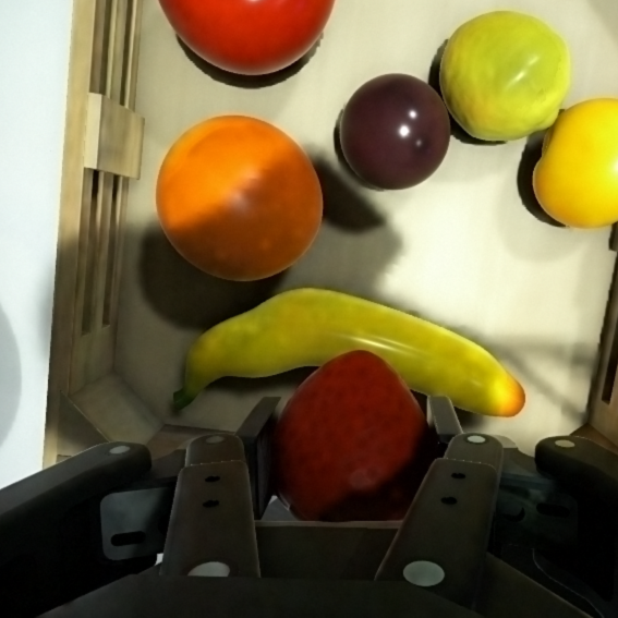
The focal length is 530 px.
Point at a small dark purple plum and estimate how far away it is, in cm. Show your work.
Position in the image: (377, 137)
Edge pixels: (395, 73), (395, 189)
Size in pixels = 189 - 73 = 116 px
Physical size ≈ 5.0 cm
Distance = focal length · physical size / size in pixels = 530 · 5.0 / 116 = 22.8 cm
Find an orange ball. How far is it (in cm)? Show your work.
Position in the image: (267, 190)
Edge pixels: (178, 138), (298, 258)
Size in pixels = √((298 - 178)² + (258 - 138)²) = 170 px
Physical size ≈ 6.8 cm
Distance = focal length · physical size / size in pixels = 530 · 6.8 / 170 = 21.2 cm
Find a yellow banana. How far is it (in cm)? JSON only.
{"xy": [397, 338], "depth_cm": 25.2}
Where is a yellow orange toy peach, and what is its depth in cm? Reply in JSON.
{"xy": [600, 185], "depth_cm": 23.6}
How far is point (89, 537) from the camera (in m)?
0.112
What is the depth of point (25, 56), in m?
0.264
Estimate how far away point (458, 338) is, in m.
0.269
